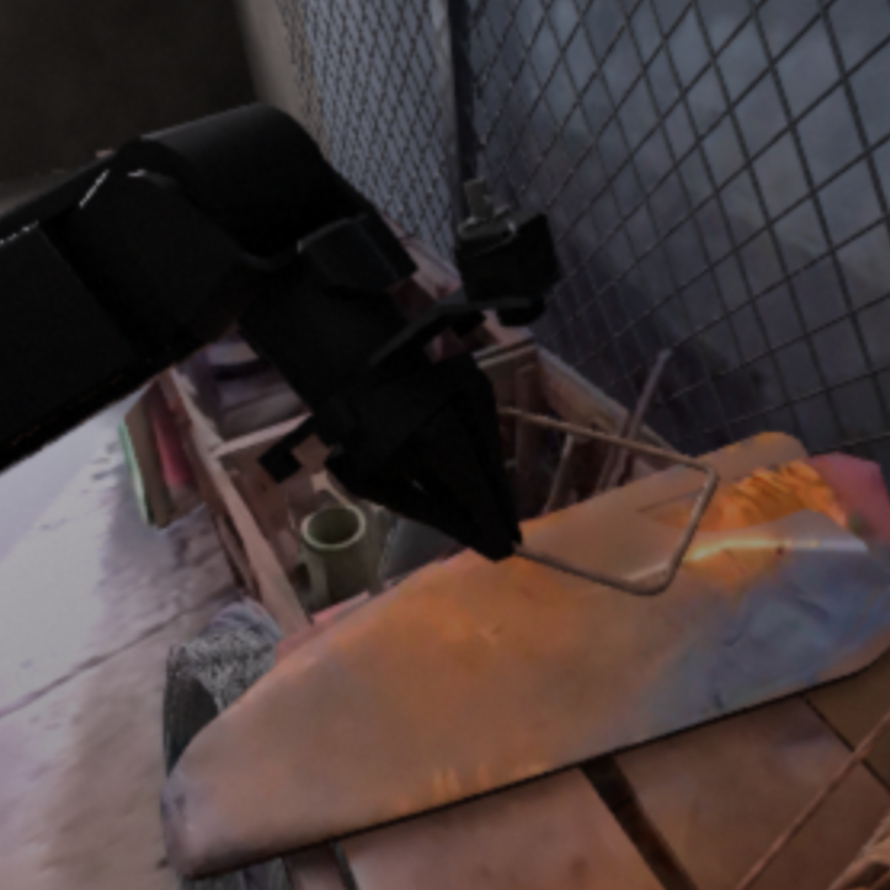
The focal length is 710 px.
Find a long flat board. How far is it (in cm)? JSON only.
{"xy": [792, 600], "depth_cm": 57.8}
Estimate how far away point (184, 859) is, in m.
0.435
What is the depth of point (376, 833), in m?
0.470
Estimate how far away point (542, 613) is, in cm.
57.3
